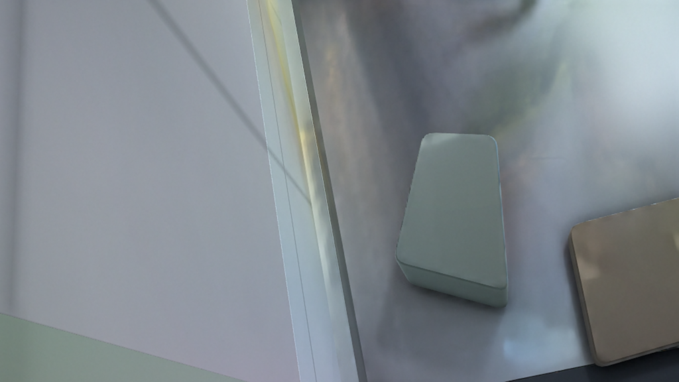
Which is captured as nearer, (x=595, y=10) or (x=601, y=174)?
(x=601, y=174)

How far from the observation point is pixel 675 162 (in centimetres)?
55.2

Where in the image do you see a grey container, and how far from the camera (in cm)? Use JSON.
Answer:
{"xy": [466, 178], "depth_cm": 51.4}

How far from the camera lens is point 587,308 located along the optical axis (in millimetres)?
507

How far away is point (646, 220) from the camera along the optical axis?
1.706 feet

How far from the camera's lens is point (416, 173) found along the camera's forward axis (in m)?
0.53

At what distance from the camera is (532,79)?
0.61 m

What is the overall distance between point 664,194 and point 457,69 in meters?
0.22

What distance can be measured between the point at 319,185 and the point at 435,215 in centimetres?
11.7

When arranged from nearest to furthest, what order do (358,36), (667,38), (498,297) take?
(498,297), (667,38), (358,36)

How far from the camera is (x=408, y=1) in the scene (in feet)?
2.21

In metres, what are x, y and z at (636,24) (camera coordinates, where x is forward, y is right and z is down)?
(0.606, 0.275, -0.154)

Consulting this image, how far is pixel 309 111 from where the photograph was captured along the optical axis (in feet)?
1.99

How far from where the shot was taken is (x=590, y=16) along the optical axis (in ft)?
2.03

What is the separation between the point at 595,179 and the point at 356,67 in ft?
0.83

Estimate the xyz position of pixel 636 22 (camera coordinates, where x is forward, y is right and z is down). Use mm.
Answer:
(606, 276, -156)

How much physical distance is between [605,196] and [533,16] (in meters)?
0.20

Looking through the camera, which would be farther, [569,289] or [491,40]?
[491,40]
